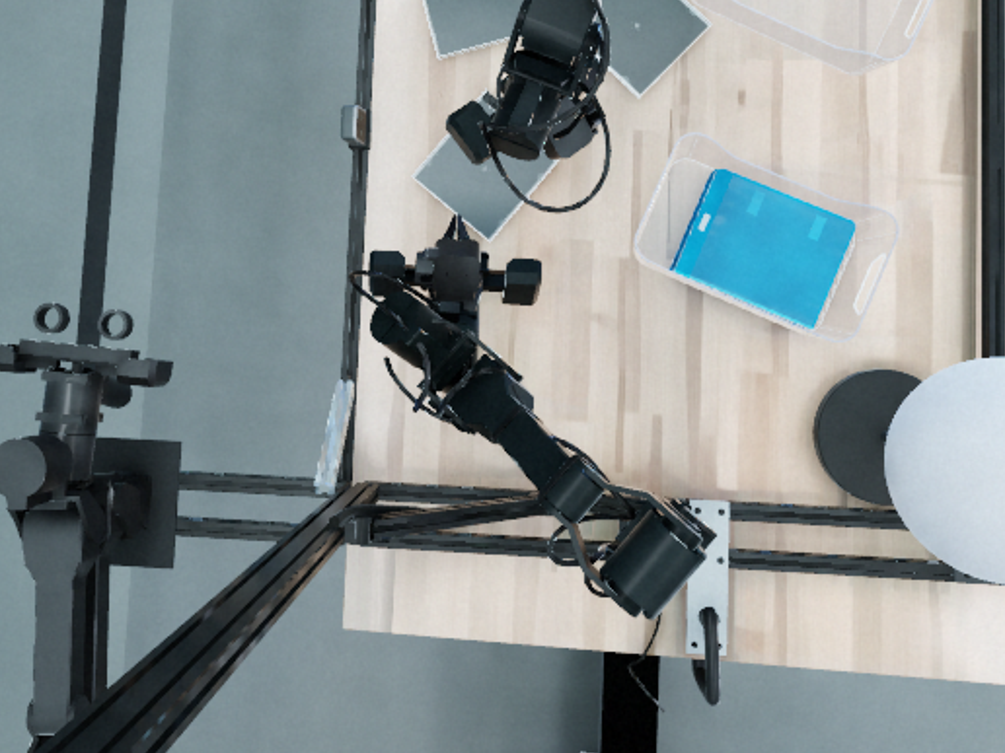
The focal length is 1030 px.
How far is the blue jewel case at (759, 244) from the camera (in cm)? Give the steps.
Physical size ≈ 17.2 cm
Edges: (695, 218), (835, 276)
Size in pixels = sqrt((835 - 695)^2 + (276 - 218)^2) = 152 px
Distance from the camera = focal length * physical size / size in pixels = 1030 * 17.2 / 152 = 116.6 cm
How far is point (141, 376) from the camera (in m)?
1.044
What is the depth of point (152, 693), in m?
0.502
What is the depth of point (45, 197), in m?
2.073
